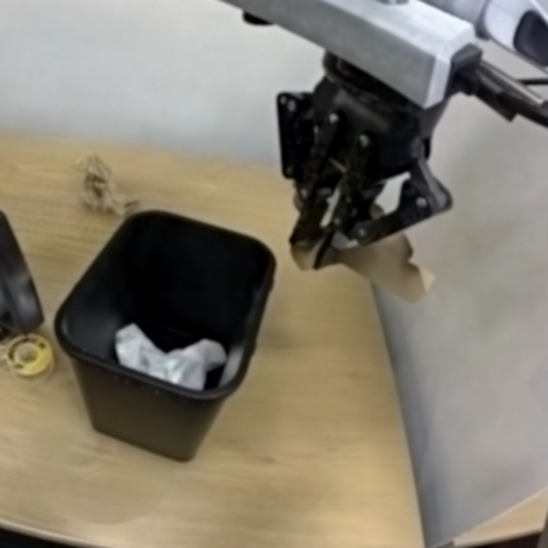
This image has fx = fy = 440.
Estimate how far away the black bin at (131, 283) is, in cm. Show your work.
True size ~ 23.0 cm
Edge pixels: (113, 439), (200, 220)
Size in pixels = sqrt((200 - 113)**2 + (439 - 220)**2) = 236 px
Distance = focal length * true size / size in pixels = 440 * 23.0 / 236 = 42.9 cm
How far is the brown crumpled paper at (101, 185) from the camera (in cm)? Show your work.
True size ~ 5.8 cm
Edge pixels: (84, 202), (111, 177)
Size in pixels = sqrt((111 - 84)**2 + (202 - 177)**2) = 37 px
Distance = focal length * true size / size in pixels = 440 * 5.8 / 37 = 69.0 cm
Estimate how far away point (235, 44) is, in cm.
74.7
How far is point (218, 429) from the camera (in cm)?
43.9
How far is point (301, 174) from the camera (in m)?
0.29
